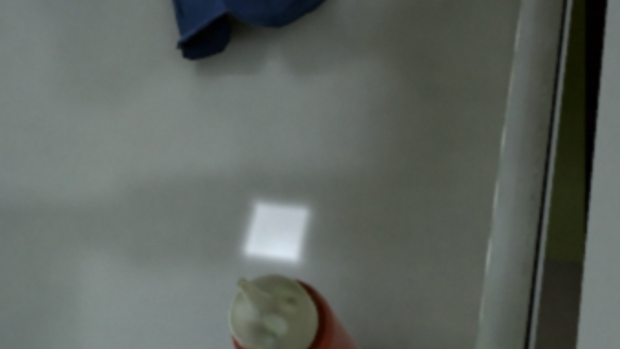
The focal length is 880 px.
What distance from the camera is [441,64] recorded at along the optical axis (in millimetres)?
644

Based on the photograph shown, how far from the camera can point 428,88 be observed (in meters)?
0.637

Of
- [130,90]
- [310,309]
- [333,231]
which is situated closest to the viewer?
[310,309]

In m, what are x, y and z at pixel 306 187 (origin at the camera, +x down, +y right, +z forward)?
(0.009, -0.003, 0.625)

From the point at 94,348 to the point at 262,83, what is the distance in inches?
9.22

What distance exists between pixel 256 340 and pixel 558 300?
113.5 centimetres

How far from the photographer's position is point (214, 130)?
666 mm

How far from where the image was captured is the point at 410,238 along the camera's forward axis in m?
0.591

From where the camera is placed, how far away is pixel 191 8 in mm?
692

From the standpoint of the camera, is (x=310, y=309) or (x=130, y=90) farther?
(x=130, y=90)

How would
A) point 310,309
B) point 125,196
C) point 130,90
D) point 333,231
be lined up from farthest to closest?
point 130,90
point 125,196
point 333,231
point 310,309

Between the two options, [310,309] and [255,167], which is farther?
[255,167]

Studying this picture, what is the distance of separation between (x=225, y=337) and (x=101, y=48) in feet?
0.942

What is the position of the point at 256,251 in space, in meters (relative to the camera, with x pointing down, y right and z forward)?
(0.053, -0.037, 0.612)

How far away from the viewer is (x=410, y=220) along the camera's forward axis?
0.596 m

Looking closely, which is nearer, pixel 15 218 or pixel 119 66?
pixel 15 218

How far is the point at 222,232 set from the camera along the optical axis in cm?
62.5

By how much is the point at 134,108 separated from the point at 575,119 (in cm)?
59.6

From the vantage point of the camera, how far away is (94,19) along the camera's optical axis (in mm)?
751

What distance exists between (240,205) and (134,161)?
0.100 m

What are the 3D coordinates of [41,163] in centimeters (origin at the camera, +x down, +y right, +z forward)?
(-0.8, -21.8, 69.4)

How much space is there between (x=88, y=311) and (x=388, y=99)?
0.864 ft

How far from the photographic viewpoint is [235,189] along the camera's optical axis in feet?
2.095
